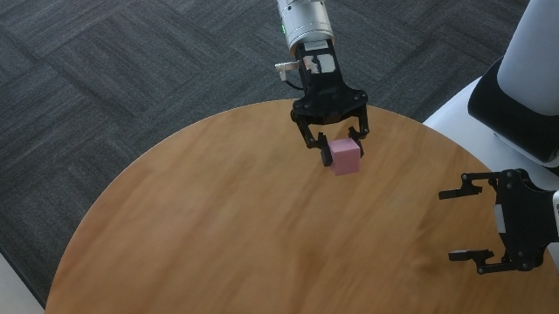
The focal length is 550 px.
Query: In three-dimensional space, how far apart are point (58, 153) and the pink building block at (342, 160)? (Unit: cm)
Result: 140.2
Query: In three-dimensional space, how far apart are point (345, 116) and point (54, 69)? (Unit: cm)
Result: 164.2
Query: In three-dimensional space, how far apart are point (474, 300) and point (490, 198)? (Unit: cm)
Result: 13.8
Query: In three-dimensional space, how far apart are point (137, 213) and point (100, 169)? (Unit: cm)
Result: 107.6
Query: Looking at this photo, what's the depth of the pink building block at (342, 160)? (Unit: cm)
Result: 60.9
